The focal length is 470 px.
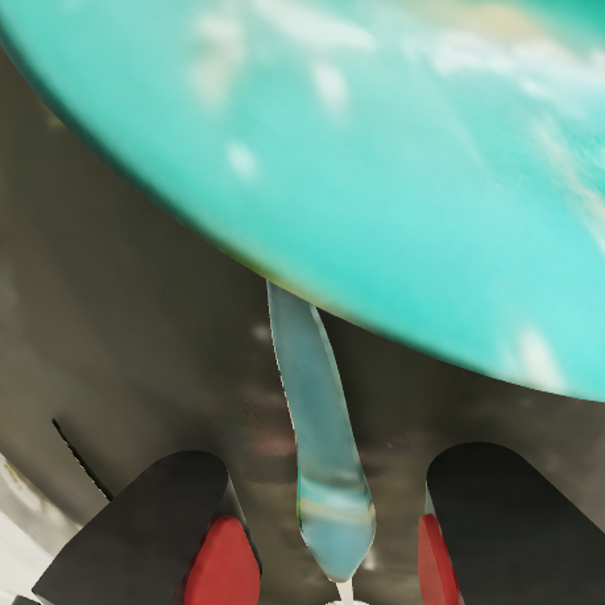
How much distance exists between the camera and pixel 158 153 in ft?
0.169

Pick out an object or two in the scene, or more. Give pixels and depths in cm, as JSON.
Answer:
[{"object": "teal handled spoon", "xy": [323, 477], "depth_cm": 10.8}]

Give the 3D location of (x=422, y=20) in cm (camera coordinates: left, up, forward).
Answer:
(-1.8, 4.9, 7.0)

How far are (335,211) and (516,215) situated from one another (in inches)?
1.03

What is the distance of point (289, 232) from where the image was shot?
5.4 cm

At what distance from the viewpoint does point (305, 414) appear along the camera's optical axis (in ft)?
0.336

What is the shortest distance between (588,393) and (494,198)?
3.0 cm

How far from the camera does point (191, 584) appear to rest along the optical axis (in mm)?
81

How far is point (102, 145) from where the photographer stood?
50 mm

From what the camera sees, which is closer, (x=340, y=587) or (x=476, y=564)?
(x=476, y=564)

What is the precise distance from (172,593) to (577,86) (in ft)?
0.400

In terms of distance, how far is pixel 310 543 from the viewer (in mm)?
121

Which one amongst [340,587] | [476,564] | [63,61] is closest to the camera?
[63,61]

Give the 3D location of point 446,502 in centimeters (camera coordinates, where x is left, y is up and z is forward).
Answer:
(-3.0, -4.2, 8.9)

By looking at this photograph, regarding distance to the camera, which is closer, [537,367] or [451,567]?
[537,367]

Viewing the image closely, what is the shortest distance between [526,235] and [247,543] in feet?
0.311

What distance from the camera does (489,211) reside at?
0.198 ft

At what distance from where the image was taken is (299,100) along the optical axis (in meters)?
0.058
